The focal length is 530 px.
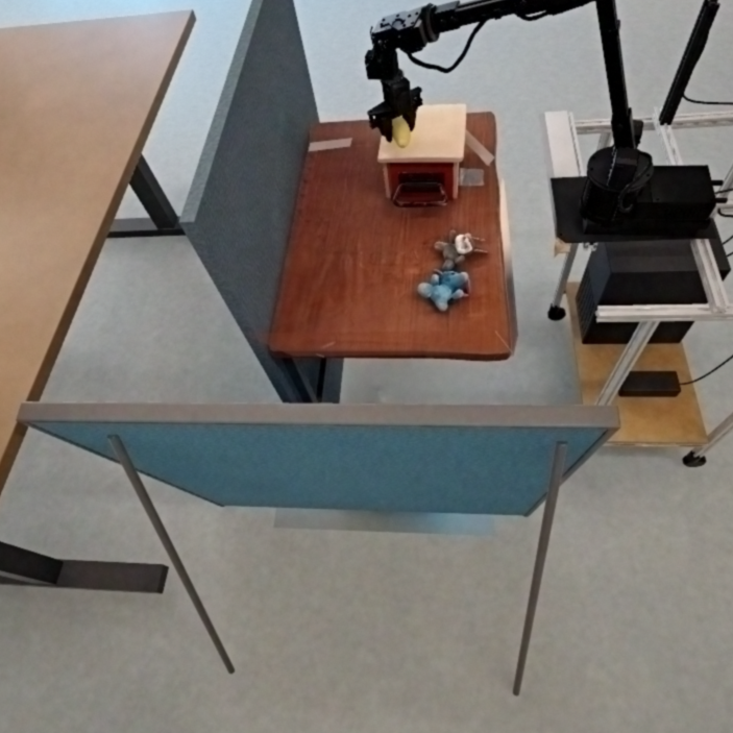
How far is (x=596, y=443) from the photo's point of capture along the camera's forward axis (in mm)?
744

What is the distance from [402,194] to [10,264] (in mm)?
788

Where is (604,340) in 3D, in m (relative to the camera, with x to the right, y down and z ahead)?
(0.636, -0.070, 1.424)

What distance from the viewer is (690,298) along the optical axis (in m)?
1.252

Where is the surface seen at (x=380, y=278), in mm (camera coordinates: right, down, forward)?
(24, -155, 948)

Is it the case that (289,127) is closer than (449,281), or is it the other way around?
(449,281)

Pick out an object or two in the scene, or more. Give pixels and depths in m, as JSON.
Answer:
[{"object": "blue elephant plush toy", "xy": [448, 279], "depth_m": 0.886}, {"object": "drawer", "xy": [425, 186], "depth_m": 0.987}]

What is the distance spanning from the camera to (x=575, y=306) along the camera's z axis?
1517 millimetres

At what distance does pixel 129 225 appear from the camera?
212.4cm

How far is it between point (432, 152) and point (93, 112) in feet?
2.926

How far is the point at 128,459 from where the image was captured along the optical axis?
871mm

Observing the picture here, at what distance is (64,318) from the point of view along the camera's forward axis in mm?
988

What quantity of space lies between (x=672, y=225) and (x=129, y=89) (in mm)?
1270

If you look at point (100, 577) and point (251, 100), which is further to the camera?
point (100, 577)

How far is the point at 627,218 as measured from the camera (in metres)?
0.891

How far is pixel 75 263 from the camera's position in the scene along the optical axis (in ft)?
3.440

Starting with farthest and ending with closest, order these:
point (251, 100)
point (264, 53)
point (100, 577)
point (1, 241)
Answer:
point (100, 577), point (1, 241), point (264, 53), point (251, 100)

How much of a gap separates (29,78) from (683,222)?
1.599 m
